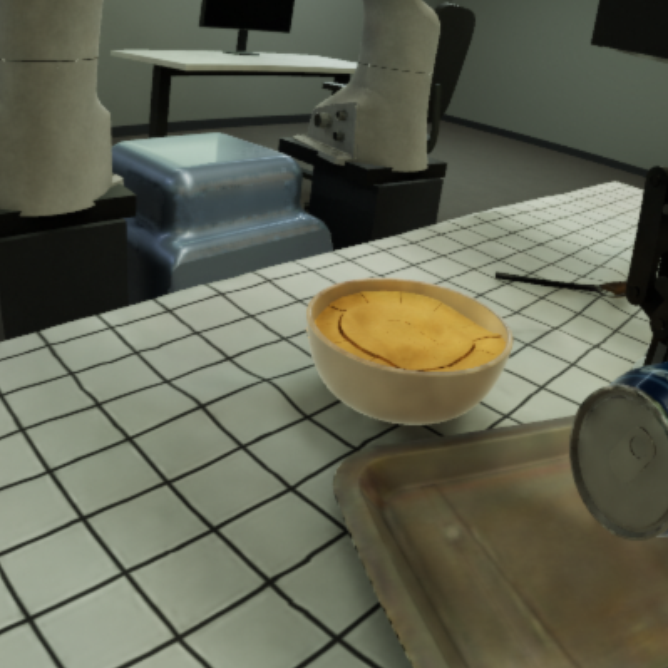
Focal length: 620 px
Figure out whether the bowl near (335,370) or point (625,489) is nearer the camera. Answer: point (625,489)
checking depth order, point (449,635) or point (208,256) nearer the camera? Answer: point (449,635)
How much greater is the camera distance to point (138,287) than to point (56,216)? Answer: 18.0 centimetres
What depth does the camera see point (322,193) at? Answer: 91.3 centimetres
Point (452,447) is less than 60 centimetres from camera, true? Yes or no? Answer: yes
